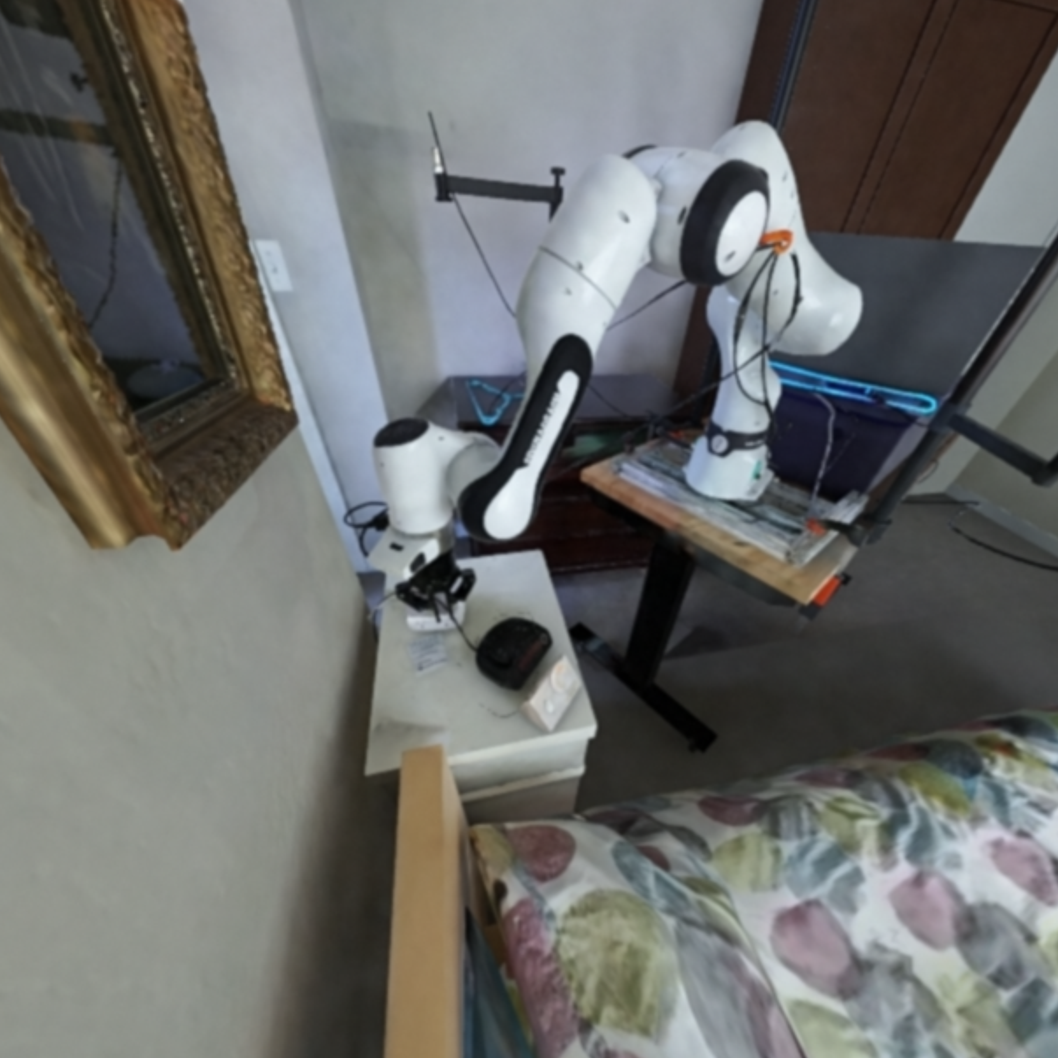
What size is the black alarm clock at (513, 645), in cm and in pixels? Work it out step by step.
Actual size ≈ 13.4 cm
Endpoints: (489, 680), (531, 621)
Size in the image = √((531 − 489)² + (680 − 621)²) = 72 px
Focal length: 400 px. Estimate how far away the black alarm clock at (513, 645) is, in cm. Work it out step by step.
Depth = focal length × actual size ÷ size in the image = 400 × 13.4 ÷ 72 = 74.4 cm
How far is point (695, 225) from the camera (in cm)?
41.7
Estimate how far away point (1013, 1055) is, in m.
0.56
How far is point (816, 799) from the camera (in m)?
0.82
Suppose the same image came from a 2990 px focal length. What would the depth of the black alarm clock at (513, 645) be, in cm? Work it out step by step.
Depth = focal length × actual size ÷ size in the image = 2990 × 13.4 ÷ 72 = 556.5 cm
